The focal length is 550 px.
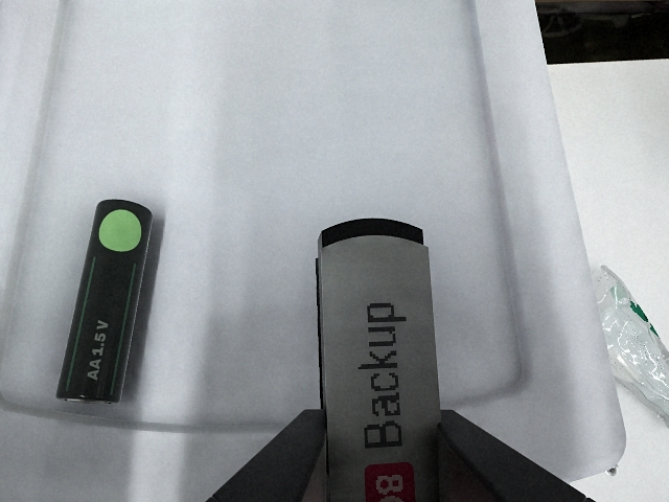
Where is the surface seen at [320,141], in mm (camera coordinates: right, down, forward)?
(-4, -33, 167)

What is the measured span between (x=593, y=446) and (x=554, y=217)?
0.061 meters

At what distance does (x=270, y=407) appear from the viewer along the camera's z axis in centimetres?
13.9

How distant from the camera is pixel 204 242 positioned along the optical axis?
15.5cm

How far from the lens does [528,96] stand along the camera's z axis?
170 mm

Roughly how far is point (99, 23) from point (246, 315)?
113 mm

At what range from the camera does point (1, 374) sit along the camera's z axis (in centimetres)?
14.2

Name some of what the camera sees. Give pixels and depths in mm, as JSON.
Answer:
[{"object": "battery", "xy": [113, 307], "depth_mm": 131}]

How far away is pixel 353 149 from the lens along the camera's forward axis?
166 millimetres

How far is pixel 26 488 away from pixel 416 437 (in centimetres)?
9.8

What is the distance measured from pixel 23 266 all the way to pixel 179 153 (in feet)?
0.174

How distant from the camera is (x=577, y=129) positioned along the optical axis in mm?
368

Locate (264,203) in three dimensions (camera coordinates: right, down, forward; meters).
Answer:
(-0.020, -0.014, 0.160)

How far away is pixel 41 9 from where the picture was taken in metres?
0.182

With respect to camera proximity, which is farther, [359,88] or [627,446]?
[627,446]

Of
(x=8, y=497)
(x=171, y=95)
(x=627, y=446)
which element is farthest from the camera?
(x=627, y=446)

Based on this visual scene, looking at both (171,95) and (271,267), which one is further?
(171,95)

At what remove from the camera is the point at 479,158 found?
0.542 ft
